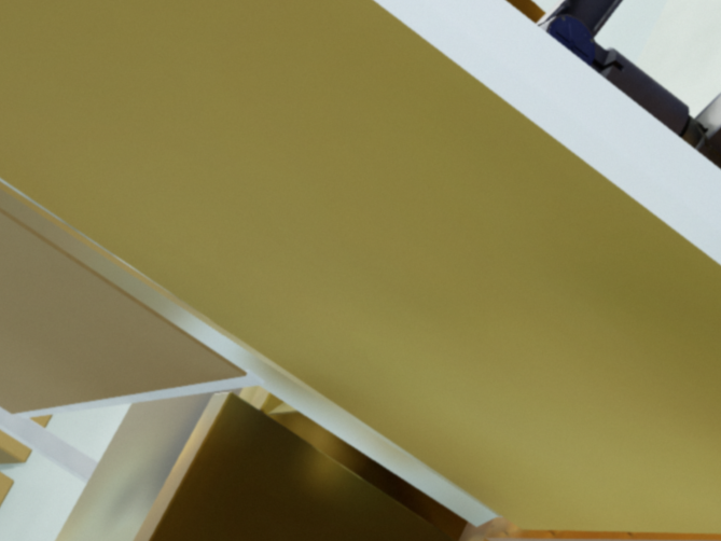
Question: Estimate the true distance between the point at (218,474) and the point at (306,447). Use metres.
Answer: 0.10 m

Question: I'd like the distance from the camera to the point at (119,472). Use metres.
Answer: 2.52 m

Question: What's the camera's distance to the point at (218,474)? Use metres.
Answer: 2.19 m

